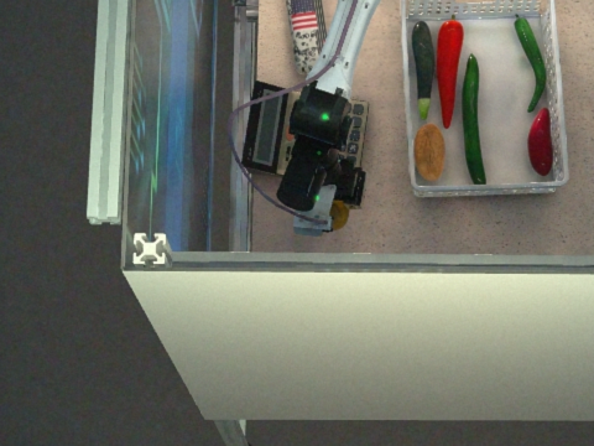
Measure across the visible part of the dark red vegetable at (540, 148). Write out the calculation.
Physical size ~ 11.0 cm
Edge pixels: (540, 110), (540, 175)
Size in pixels = 175 - 110 = 65 px
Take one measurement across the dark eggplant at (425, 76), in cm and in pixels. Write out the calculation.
Physical size ~ 14.7 cm
Edge pixels: (420, 21), (429, 109)
Size in pixels = sqrt((429 - 420)**2 + (109 - 21)**2) = 88 px
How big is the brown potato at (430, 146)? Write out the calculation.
Physical size ~ 9.2 cm
Edge pixels: (430, 123), (430, 180)
Size in pixels = 180 - 123 = 57 px
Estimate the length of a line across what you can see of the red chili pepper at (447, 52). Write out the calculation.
Physical size ~ 16.7 cm
Edge pixels: (440, 110), (453, 13)
Size in pixels = sqrt((453 - 440)**2 + (110 - 13)**2) = 98 px
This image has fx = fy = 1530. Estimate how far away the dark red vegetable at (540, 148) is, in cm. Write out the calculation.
Depth = focal length * physical size / size in pixels = 1530 * 11.0 / 65 = 258.9 cm
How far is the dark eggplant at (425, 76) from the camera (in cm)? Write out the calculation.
Depth = focal length * physical size / size in pixels = 1530 * 14.7 / 88 = 255.6 cm
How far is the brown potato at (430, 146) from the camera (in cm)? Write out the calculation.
Depth = focal length * physical size / size in pixels = 1530 * 9.2 / 57 = 246.9 cm
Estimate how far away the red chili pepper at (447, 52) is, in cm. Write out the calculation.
Depth = focal length * physical size / size in pixels = 1530 * 16.7 / 98 = 260.7 cm
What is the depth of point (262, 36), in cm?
253.0
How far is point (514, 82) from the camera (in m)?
2.52
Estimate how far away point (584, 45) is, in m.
2.55
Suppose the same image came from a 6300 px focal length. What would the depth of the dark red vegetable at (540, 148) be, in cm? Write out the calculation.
Depth = focal length * physical size / size in pixels = 6300 * 11.0 / 65 = 1066.2 cm
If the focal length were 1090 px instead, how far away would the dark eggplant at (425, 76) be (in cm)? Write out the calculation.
Depth = focal length * physical size / size in pixels = 1090 * 14.7 / 88 = 182.1 cm
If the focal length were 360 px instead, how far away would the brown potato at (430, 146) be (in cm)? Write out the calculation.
Depth = focal length * physical size / size in pixels = 360 * 9.2 / 57 = 58.1 cm
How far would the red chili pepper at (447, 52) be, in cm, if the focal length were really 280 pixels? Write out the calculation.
Depth = focal length * physical size / size in pixels = 280 * 16.7 / 98 = 47.7 cm
